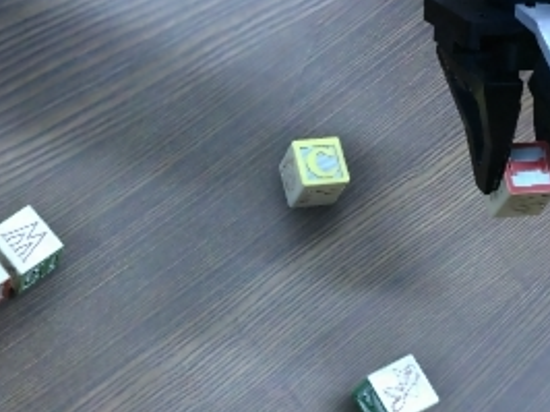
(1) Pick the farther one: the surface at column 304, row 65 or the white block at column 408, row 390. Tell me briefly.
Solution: It's the surface at column 304, row 65.
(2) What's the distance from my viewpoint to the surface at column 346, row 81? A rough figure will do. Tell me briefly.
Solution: 75 cm or so.
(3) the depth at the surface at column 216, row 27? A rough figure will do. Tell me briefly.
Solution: I'd say 75 cm.
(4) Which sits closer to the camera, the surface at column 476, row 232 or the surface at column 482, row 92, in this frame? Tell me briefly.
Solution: Going with the surface at column 482, row 92.
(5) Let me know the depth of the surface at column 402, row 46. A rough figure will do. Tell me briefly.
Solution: About 78 cm from the camera.
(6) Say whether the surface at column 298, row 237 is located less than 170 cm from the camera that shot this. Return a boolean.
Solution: true
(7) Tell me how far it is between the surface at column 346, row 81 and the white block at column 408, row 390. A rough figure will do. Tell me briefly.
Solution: Somewhere around 21 cm.
